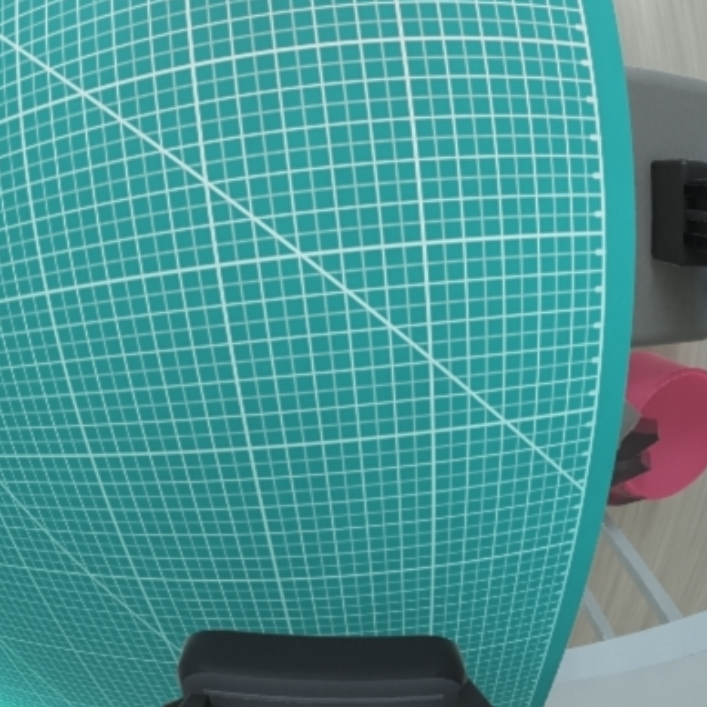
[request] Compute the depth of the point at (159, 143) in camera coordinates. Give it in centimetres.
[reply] Approximately 10.5 centimetres
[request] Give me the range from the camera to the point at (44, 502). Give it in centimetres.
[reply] Approximately 13.5 centimetres
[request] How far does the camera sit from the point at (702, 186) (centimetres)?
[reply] Approximately 51.8 centimetres
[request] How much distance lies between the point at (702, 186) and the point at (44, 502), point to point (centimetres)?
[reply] Approximately 73.9 centimetres
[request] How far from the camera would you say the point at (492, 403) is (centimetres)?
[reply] Approximately 13.0 centimetres
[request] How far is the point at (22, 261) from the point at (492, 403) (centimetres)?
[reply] Approximately 13.5 centimetres
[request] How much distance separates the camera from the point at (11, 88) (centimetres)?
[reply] Approximately 9.6 centimetres
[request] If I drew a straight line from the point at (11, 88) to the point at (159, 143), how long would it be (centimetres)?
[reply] Approximately 5.0 centimetres
